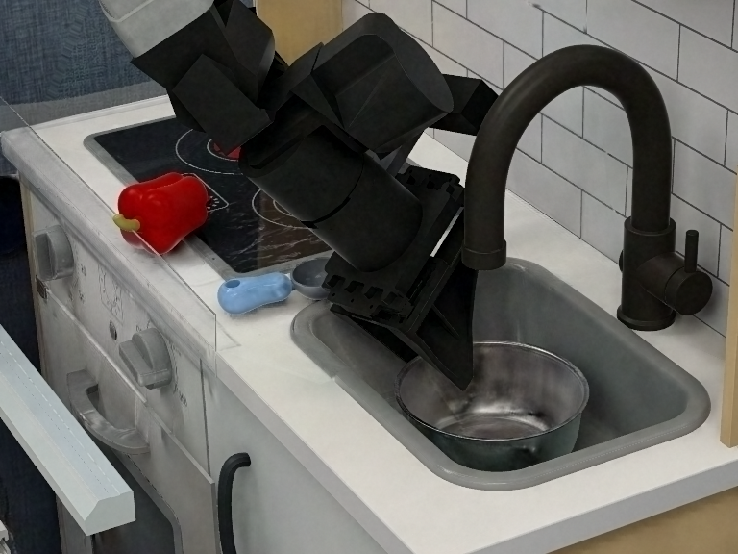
Q: Pick the farther one: the tap lever at column 686, row 282 or the oven knob at column 53, row 265.
A: The oven knob.
Q: Give the 3D distance separating the red capsicum at column 170, row 195 and the tap lever at column 686, row 282.
A: Approximately 0.35 m.
Q: Would you say the red capsicum at column 170, row 195 or pixel column 258, row 15 is farther from the camera?
A: Pixel column 258, row 15.
Q: Which has the lower depth value, pixel column 599, row 540 or pixel column 598, row 419?
A: Pixel column 599, row 540.
Q: I want to know how far pixel column 299, row 225 is from the camera.
A: Approximately 1.38 m.
